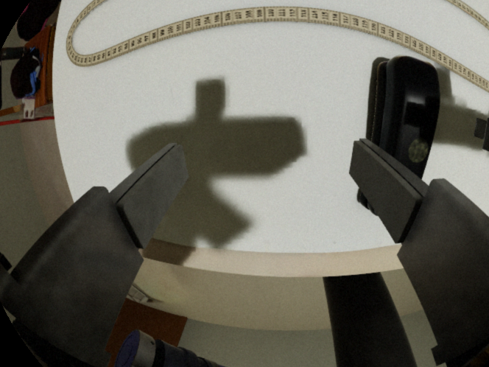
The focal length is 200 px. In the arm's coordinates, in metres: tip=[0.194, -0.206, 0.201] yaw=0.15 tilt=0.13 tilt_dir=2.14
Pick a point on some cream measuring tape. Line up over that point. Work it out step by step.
Cream measuring tape: at (348, 21)
Where the gripper would land: (273, 127)
Gap right in the picture ≈ 0.074 m
Gap up in the picture ≈ 0.106 m
Picture right, in the arm's axes = (cos(yaw), sin(yaw)) = (cos(0.15), sin(0.15)) = (0.989, 0.149)
Picture up, in the arm's axes = (-sin(yaw), cos(yaw)) = (-0.149, 0.989)
Move = gap right * picture right + gap up * picture up = 0.074 * (0.989, 0.149) + 0.106 * (-0.149, 0.989) = (0.057, 0.116) m
Goal = tip + move = (0.194, -0.206) + (0.057, 0.116) = (0.251, -0.090) m
Length of the move = sqrt(0.057^2 + 0.116^2) = 0.129 m
Lined up before the move (within 0.02 m)? 0.129 >= 0.02, so no
